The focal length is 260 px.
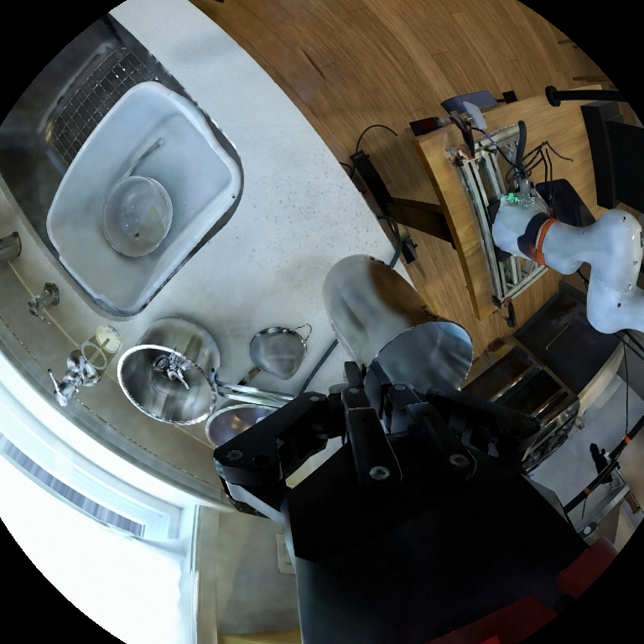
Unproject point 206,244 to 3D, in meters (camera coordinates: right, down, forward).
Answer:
(-0.175, -0.118, 0.356)

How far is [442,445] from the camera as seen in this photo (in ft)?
0.230

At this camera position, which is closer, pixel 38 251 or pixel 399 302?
pixel 399 302

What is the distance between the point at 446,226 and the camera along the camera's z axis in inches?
24.97

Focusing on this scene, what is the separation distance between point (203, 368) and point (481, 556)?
39.1cm

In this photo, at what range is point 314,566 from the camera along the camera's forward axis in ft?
0.108

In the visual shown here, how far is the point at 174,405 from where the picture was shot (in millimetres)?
415

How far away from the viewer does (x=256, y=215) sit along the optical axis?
0.348 metres

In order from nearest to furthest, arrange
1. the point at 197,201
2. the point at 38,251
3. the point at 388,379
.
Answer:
1. the point at 388,379
2. the point at 38,251
3. the point at 197,201

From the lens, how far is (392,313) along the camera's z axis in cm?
15.9

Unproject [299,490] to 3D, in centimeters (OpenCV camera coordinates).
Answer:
(-0.6, 4.7, 6.2)

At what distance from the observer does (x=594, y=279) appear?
291 mm

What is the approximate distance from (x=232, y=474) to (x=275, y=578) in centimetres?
72.2

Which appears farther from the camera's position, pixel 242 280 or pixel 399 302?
pixel 242 280

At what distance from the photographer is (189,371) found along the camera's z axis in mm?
455

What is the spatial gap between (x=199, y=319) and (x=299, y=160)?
0.304m

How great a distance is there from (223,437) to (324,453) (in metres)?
0.302
